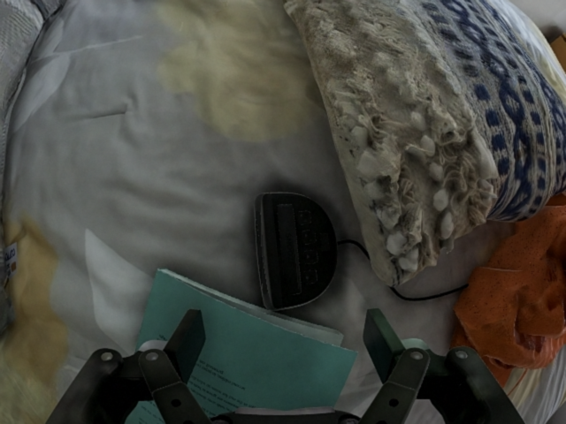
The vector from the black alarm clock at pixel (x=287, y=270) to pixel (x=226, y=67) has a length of 9.0 in.
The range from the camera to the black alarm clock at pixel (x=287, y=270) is 7.2 in.
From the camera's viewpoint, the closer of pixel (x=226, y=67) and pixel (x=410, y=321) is pixel (x=410, y=321).
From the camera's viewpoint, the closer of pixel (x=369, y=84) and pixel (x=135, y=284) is pixel (x=369, y=84).
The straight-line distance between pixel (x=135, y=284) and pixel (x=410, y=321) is 10.4 in.
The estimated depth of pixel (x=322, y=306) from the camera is 8.4 in.
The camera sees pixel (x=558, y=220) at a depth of 5.4 in.
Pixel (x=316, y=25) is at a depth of 7.3 in.
